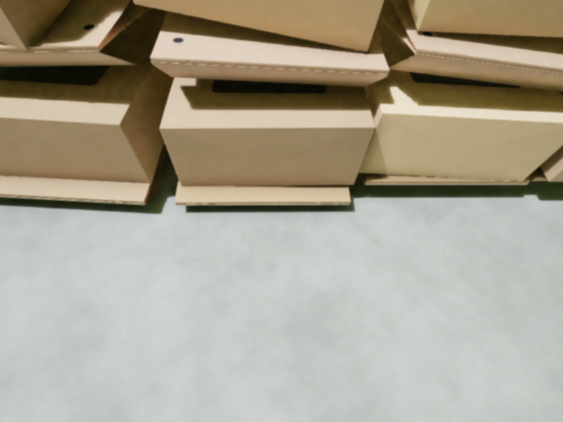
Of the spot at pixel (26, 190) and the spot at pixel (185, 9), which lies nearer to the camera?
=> the spot at pixel (185, 9)
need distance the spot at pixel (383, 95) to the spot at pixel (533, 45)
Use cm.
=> about 8.9 centimeters
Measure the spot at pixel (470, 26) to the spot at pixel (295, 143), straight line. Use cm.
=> about 11.5 centimeters
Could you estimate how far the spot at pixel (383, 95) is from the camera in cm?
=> about 20.7 centimeters
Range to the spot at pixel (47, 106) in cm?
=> about 19.9 centimeters
